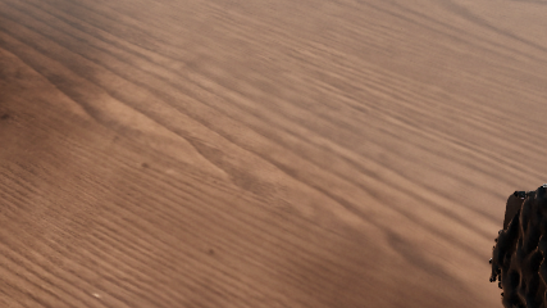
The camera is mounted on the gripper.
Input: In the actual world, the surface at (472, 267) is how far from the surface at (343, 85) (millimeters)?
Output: 138 mm
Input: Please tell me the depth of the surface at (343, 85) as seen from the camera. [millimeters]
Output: 358 mm
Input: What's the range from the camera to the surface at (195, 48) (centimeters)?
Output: 37.2 cm
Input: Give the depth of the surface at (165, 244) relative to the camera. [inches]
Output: 10.3 in
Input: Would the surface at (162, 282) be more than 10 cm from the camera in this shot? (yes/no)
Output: yes
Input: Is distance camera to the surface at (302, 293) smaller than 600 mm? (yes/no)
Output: yes
